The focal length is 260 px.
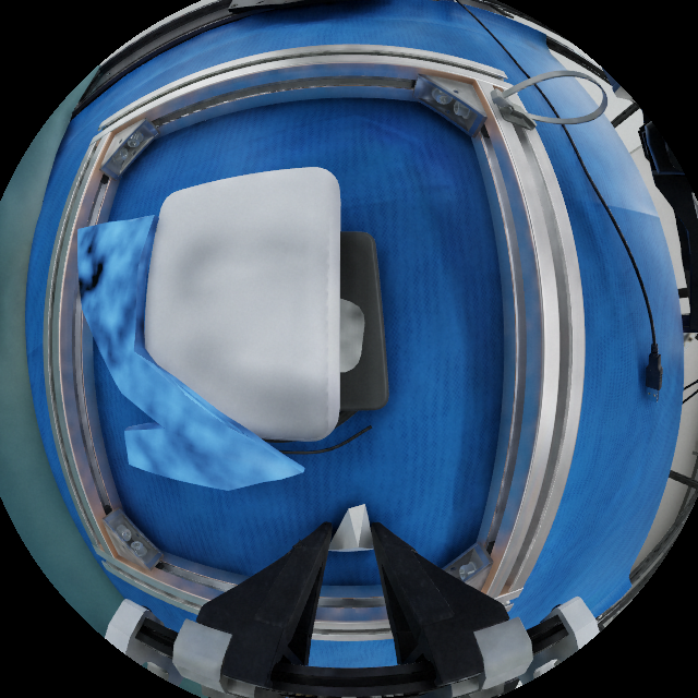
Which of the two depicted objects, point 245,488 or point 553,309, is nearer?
point 553,309

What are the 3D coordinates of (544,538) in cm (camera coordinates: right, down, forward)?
(10.2, 9.9, 8.3)

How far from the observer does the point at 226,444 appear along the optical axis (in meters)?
0.067

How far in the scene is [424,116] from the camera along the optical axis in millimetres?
109

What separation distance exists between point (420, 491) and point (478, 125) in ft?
0.645

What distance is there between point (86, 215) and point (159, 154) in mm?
65

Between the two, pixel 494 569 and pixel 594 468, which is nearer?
pixel 494 569

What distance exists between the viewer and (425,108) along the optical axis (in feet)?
0.358

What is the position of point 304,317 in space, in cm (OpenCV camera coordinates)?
(-1.2, -0.8, 7.0)

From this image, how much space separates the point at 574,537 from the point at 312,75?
36.9cm

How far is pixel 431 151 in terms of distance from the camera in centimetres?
11.0

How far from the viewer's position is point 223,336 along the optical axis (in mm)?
70

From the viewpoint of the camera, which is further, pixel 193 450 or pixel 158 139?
pixel 158 139

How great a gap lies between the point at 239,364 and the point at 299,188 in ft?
0.186

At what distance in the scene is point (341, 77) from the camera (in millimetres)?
97

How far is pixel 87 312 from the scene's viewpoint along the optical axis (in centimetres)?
6.8

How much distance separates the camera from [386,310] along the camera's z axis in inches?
4.39
